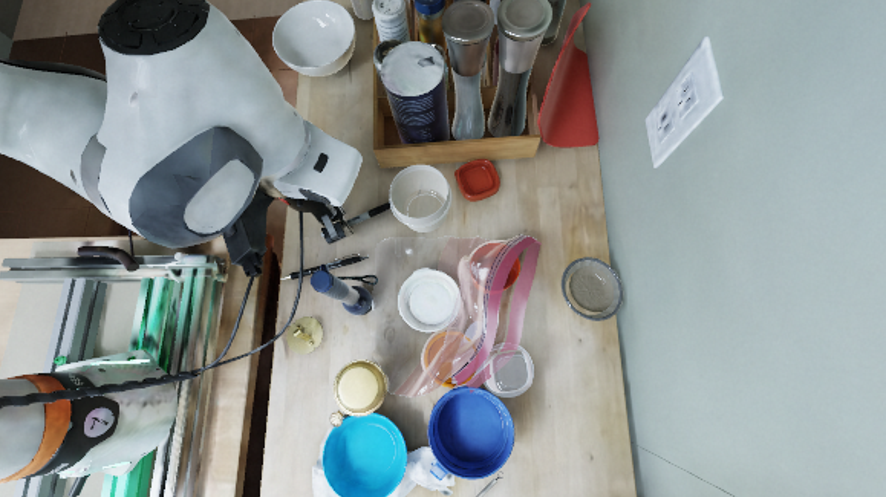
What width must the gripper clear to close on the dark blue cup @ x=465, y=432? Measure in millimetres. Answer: 109 millimetres.
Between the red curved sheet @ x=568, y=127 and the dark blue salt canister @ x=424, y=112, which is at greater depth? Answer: The red curved sheet.
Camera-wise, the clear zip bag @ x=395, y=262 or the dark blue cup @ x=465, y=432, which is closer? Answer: The dark blue cup.
